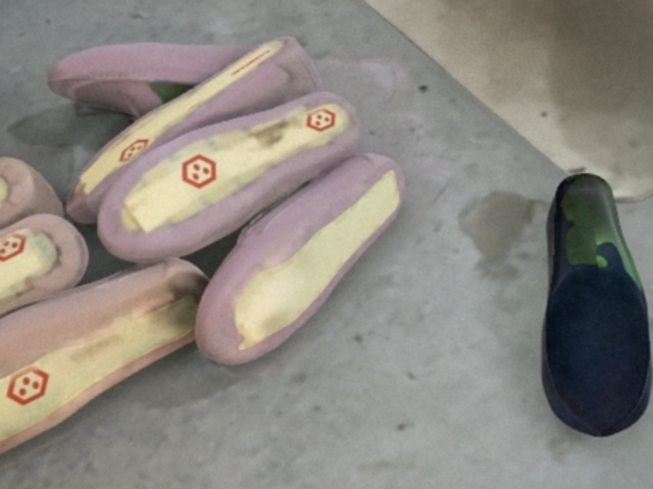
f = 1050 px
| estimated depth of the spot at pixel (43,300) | 79.7 centimetres |
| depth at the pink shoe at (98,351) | 78.7 centimetres |
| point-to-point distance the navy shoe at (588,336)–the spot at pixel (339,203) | 22.3 centimetres |
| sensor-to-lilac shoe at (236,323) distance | 79.8 centimetres |
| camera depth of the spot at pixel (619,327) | 79.1 centimetres |
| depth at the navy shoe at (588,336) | 79.1 centimetres |
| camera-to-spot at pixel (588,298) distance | 79.8 centimetres |
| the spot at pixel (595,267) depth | 80.6 centimetres |
